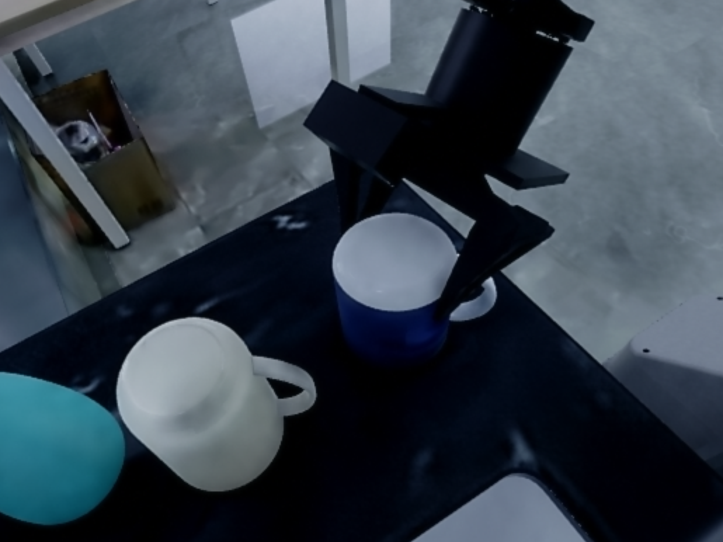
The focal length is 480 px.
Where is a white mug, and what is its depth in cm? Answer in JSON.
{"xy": [176, 374], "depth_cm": 26.6}
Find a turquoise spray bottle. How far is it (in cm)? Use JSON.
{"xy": [23, 420], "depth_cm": 25.9}
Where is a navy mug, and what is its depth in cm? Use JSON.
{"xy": [396, 309], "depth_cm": 27.7}
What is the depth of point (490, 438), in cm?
31.4
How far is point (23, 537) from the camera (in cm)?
32.3
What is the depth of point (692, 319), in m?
0.84
